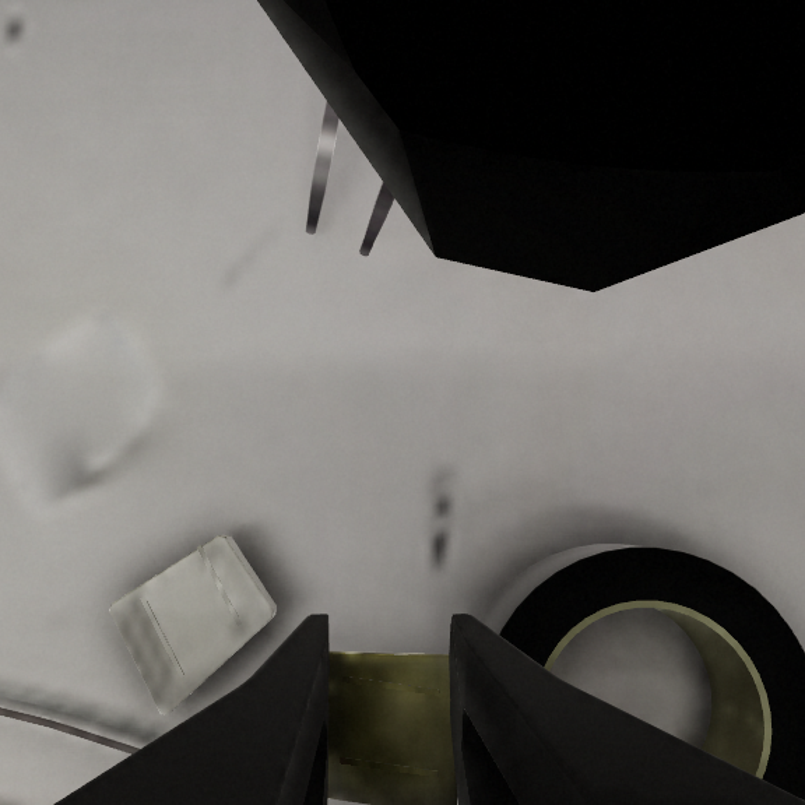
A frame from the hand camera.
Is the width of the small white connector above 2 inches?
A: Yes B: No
B: No

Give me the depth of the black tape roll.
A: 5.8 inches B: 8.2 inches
A: 5.8 inches

